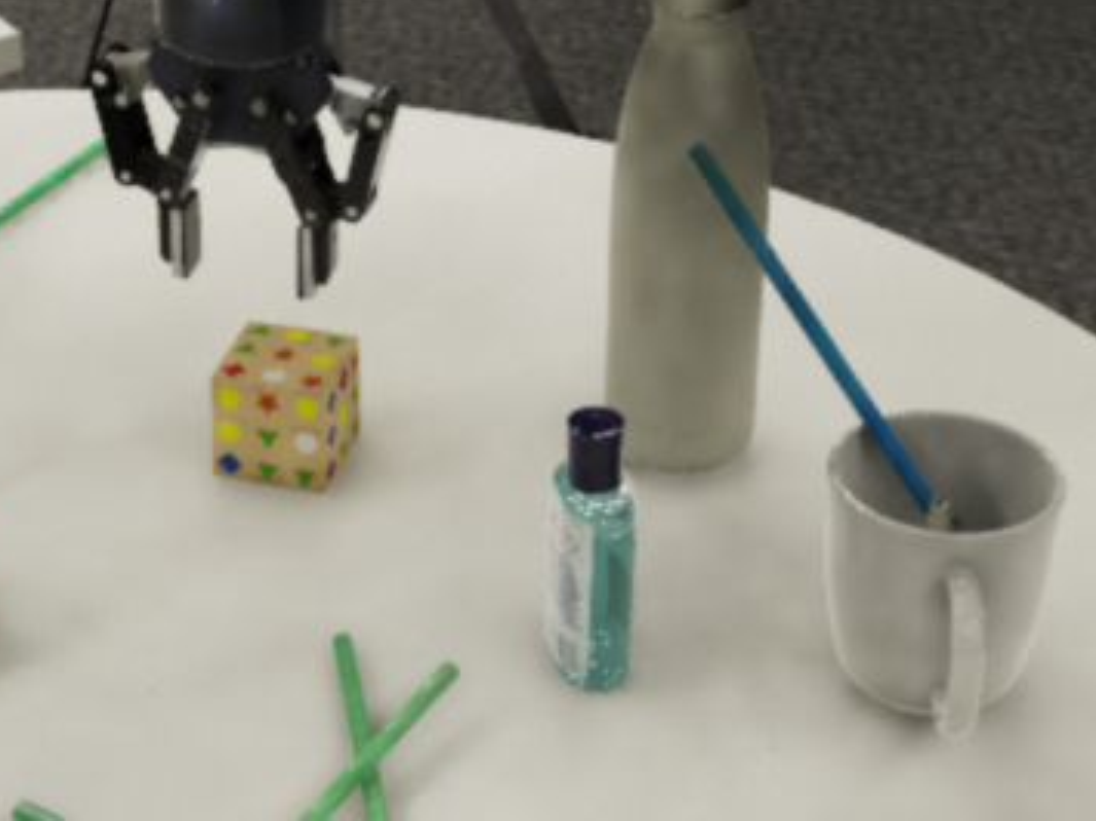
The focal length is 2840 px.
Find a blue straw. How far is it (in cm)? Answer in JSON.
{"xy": [884, 442], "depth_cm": 114.2}
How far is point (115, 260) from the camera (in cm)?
147.1
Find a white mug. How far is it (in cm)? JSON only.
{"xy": [927, 600], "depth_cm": 109.3}
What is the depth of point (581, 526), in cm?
111.3
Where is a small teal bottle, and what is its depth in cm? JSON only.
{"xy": [575, 615], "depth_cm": 113.4}
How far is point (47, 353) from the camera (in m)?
1.387
